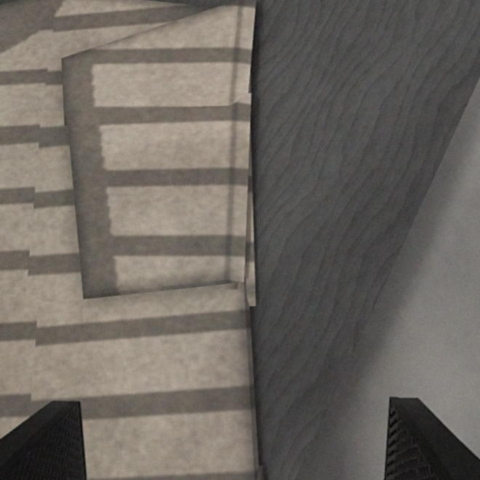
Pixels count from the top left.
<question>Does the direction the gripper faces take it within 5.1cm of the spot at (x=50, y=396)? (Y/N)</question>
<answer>N.</answer>
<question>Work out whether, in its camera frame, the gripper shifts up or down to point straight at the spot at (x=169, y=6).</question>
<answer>up</answer>
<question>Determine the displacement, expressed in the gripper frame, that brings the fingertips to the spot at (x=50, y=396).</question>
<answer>7.2cm left, 3.4cm down, 6.8cm forward.</answer>
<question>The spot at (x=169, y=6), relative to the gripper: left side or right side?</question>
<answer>left</answer>
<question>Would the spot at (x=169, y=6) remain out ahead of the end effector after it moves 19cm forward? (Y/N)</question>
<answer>N.</answer>
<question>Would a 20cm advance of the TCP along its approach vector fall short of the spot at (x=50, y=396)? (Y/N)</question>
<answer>N.</answer>
